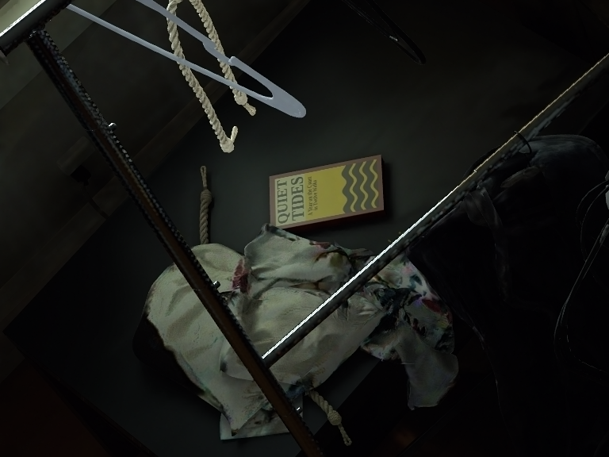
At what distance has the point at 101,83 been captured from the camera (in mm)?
3776

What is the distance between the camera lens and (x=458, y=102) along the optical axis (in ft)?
11.53

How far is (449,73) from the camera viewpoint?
11.637 feet

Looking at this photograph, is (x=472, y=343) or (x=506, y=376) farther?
(x=472, y=343)

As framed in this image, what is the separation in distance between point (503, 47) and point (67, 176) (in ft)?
2.69

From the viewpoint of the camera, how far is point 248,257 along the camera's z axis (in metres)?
3.44

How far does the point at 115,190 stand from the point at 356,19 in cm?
58.1

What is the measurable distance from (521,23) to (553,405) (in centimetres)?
94.7

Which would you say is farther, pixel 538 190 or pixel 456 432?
pixel 456 432

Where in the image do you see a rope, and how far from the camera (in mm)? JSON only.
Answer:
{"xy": [226, 147], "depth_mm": 2619}

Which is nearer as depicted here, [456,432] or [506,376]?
[506,376]

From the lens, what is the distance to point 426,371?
337.4 centimetres

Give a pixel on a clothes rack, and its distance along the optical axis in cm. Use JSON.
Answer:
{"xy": [177, 249], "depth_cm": 261.5}

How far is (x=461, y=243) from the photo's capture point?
10.316ft

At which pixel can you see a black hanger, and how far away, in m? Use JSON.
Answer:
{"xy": [405, 40], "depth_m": 2.331}

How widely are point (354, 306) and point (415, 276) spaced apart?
104 mm

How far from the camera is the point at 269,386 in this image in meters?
2.91

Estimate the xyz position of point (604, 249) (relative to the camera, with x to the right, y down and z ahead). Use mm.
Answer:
(365, 26, 2703)

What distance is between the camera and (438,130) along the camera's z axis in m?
3.50

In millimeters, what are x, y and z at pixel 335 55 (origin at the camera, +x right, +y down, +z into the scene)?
(51, -282, 3631)
